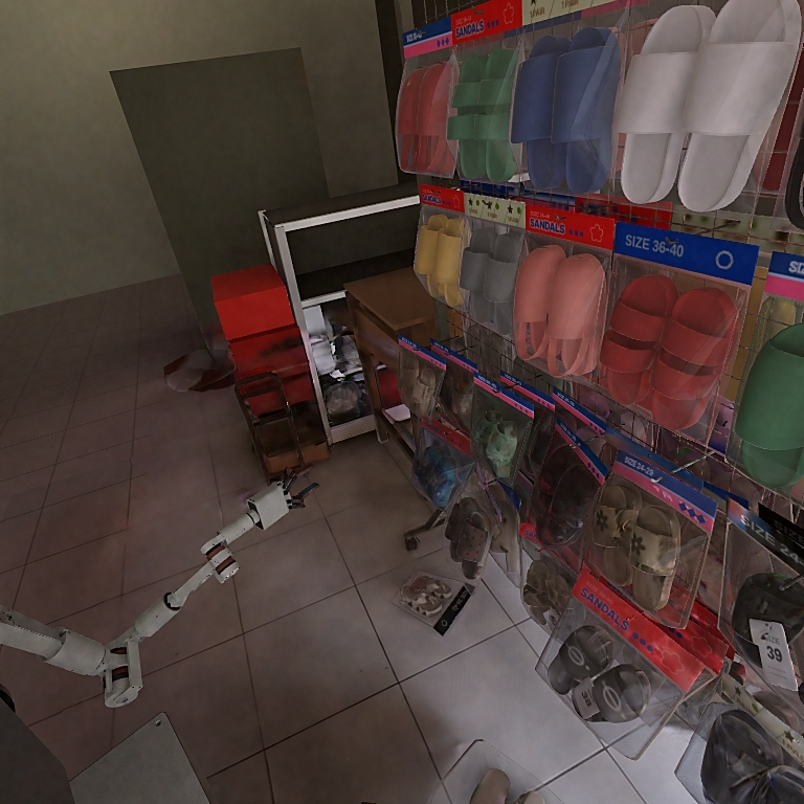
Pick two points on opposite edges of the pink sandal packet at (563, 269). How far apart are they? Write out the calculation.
Physical size ≈ 28.0 cm
Edge pixels: (550, 374), (571, 211)
Size in the image = sqrt((571 - 550)^2 + (374 - 211)^2) = 164 px
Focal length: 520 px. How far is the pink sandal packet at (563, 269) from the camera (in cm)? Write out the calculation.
Distance = focal length * physical size / size in the image = 520 * 28.0 / 164 = 88.8 cm
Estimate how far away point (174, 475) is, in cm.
261.8
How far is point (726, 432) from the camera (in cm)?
85.5
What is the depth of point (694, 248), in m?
0.68
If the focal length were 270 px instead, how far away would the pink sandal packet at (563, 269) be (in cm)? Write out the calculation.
Distance = focal length * physical size / size in the image = 270 * 28.0 / 164 = 46.1 cm
